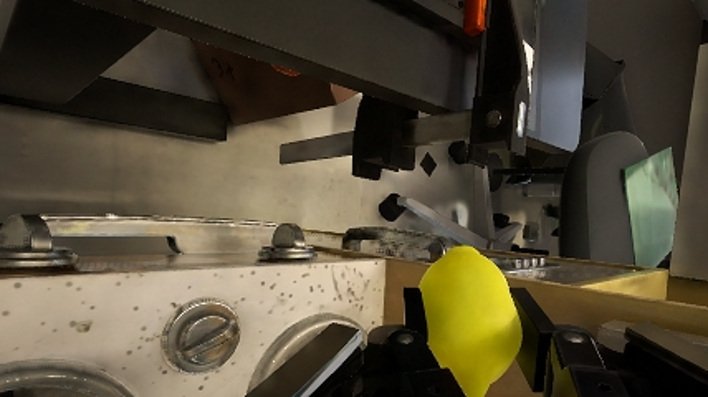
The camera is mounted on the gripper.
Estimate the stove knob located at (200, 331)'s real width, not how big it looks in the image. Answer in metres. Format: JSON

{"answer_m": 0.035}

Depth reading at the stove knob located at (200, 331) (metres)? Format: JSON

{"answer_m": 0.296}

